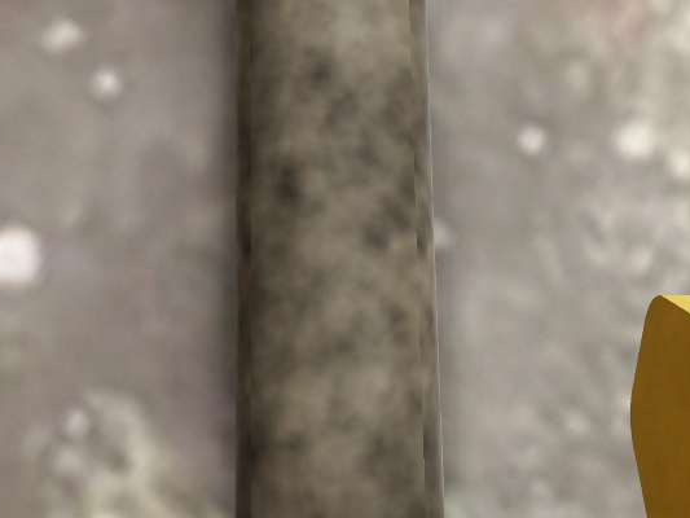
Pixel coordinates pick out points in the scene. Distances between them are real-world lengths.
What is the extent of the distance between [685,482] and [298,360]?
0.048 m

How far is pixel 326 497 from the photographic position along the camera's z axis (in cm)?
10.8

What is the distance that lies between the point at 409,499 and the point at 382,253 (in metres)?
0.028

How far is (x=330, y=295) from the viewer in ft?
0.364

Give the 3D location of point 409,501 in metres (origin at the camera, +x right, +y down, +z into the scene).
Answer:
(0.007, 0.027, 0.110)

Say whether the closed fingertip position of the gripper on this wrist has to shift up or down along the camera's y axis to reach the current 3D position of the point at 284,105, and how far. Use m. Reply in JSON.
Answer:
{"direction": "up", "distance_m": 0.025}

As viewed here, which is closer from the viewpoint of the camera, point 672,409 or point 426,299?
point 672,409

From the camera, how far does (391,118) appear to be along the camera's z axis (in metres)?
0.116

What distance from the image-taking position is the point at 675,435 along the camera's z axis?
0.077 m

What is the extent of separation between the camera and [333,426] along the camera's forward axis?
109 millimetres

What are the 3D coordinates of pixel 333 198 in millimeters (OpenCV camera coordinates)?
(-1, -7, 112)

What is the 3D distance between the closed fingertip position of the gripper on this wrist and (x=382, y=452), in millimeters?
30

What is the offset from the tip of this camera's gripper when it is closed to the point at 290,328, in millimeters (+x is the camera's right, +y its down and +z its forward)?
(-2, 1, 26)

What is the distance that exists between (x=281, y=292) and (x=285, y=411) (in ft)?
0.044

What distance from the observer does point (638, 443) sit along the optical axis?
87 mm

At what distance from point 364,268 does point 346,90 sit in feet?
0.069

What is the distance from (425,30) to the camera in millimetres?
123

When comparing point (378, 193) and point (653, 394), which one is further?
point (378, 193)

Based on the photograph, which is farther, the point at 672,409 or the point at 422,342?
the point at 422,342

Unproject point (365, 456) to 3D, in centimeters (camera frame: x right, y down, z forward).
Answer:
(0.2, 2.2, 10.9)

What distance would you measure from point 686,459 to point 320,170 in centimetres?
5.4

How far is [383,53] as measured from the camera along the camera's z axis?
0.381 ft

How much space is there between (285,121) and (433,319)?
2.9 centimetres

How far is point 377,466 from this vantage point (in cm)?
10.9
